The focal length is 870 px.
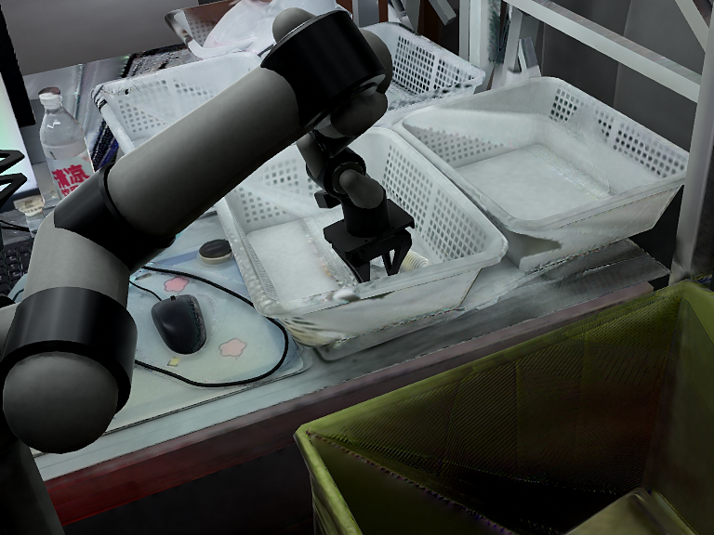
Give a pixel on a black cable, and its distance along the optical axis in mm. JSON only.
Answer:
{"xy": [275, 368], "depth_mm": 1074}

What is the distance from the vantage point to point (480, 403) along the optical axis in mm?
1102

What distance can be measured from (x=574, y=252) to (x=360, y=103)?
0.619 m

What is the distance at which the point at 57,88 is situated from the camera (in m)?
1.263

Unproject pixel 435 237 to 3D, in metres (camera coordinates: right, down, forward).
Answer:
(0.111, -0.043, 1.235)

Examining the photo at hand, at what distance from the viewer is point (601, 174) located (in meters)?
1.384

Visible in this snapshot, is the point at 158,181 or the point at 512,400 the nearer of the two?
the point at 158,181

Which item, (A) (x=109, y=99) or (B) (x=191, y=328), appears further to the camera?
(A) (x=109, y=99)

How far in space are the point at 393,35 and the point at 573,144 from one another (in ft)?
1.600

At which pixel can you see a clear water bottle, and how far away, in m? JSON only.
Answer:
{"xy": [65, 159], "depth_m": 1.289}

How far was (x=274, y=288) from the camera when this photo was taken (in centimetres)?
121.5

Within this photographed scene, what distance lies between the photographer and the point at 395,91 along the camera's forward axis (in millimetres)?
1710

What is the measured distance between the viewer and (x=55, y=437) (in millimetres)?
603

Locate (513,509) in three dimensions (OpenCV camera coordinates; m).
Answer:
(0.219, 0.338, 1.221)

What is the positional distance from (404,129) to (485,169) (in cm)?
17.3

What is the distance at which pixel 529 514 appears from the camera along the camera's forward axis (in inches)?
48.96

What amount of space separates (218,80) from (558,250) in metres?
0.762

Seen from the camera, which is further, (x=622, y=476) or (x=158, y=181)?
(x=622, y=476)

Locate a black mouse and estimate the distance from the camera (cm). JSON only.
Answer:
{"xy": [179, 311], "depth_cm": 113.5}

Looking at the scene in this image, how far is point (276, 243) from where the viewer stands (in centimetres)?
130.5
